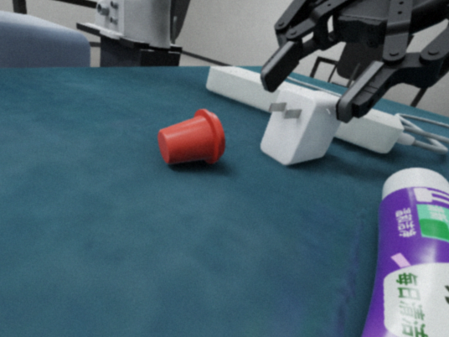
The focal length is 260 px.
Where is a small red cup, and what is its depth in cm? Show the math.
Pixel: (178, 142)
Edge pixels: (163, 158), (222, 128)
Size in pixels = √((222 − 163)² + (158 − 128)²) = 66 px
Real size ≈ 3.8 cm
Distance = focal length × real size ÷ size in pixels = 260 × 3.8 ÷ 66 = 15.0 cm
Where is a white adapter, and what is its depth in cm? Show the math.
Pixel: (308, 121)
Edge pixels: (293, 163), (311, 90)
Size in pixels = √((311 − 293)² + (163 − 90)²) = 75 px
Real size ≈ 5.3 cm
Distance = focal length × real size ÷ size in pixels = 260 × 5.3 ÷ 75 = 18.4 cm
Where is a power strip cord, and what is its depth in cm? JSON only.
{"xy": [421, 119], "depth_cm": 53.3}
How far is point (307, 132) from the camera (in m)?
0.17
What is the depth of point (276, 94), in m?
0.30
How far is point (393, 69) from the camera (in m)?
0.16
